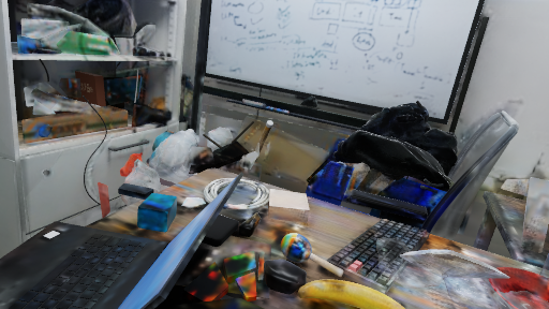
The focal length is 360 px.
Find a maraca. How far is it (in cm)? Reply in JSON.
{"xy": [300, 253], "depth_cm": 65.3}
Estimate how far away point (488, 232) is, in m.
1.301
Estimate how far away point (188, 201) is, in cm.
82.4
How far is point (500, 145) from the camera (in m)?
0.967
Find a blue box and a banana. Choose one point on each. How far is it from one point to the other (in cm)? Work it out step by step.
Blue box: at (159, 207), depth ~ 71.3 cm
Banana: at (326, 287), depth ~ 58.1 cm
Offset in the image plane ~ 33.1 cm
Depth offset = 71.3 - 58.1 = 13.2 cm
Total distance = sqrt(offset in the image plane**2 + depth offset**2) = sqrt(33.1**2 + 13.2**2) = 35.6 cm
